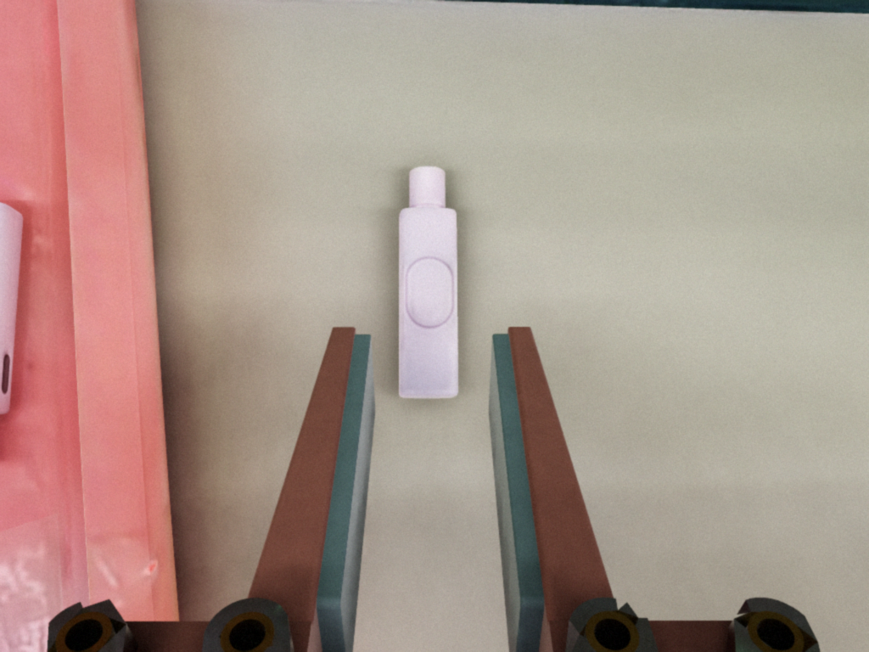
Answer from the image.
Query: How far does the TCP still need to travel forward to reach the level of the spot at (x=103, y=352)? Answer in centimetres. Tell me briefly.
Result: About 1.1 centimetres.
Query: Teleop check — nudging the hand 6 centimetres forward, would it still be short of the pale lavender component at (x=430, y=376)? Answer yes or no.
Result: no
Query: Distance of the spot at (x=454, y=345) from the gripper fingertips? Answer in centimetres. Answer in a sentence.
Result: The fingertips are 3.4 centimetres from the spot at (x=454, y=345).
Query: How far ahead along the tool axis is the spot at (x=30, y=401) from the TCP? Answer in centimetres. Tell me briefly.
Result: Roughly 1.6 centimetres.
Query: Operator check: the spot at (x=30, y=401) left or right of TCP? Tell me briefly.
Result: Left, judging by the image.
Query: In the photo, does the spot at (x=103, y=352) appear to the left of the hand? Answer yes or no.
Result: yes
